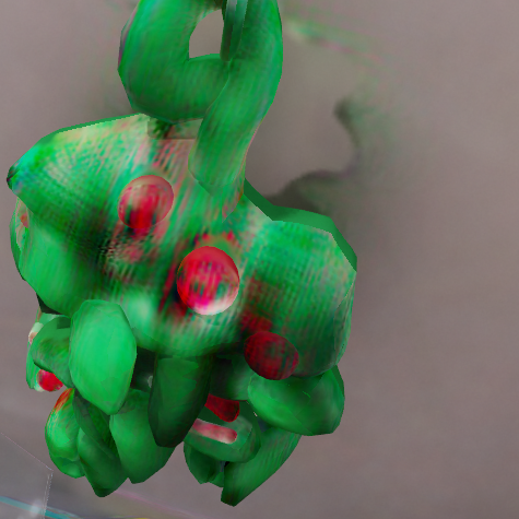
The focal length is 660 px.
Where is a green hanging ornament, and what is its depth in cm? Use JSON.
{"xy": [150, 191], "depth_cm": 11.7}
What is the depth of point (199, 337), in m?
0.121
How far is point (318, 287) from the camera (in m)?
0.123
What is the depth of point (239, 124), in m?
0.117
